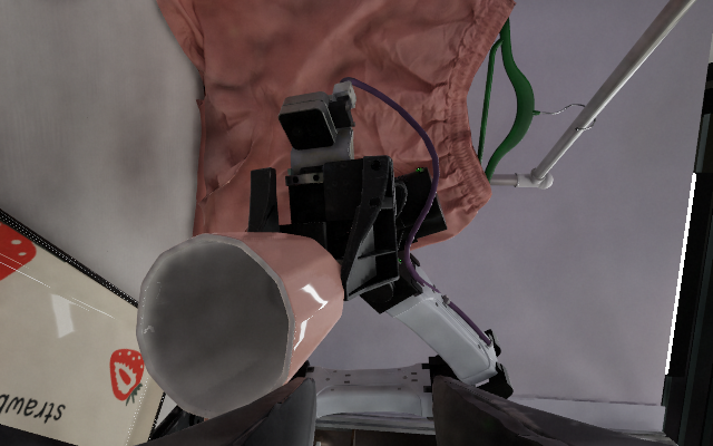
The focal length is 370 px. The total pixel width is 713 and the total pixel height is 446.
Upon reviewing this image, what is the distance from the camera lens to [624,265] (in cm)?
83.8

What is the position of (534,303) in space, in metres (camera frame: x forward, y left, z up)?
(0.868, -0.417, -0.190)

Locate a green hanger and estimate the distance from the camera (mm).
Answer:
(521, 124), 521 mm

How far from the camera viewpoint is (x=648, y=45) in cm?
38.8

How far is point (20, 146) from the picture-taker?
271 mm

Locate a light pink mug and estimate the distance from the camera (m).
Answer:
(263,307), 0.264 m

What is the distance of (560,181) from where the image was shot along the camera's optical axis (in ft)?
2.698

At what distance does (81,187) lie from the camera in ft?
1.069

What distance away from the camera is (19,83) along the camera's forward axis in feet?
0.881

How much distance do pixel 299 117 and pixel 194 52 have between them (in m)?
0.280

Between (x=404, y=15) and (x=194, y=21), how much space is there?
0.272 metres

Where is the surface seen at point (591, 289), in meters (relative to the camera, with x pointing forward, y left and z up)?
(0.852, -0.540, -0.153)

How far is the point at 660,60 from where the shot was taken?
77.0 cm

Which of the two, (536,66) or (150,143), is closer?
(150,143)

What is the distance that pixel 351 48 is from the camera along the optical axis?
509 mm

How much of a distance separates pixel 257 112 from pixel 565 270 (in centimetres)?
74.9

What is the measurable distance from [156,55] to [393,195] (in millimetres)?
334

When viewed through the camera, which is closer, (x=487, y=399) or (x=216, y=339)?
(x=487, y=399)

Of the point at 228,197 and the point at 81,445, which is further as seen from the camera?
the point at 228,197
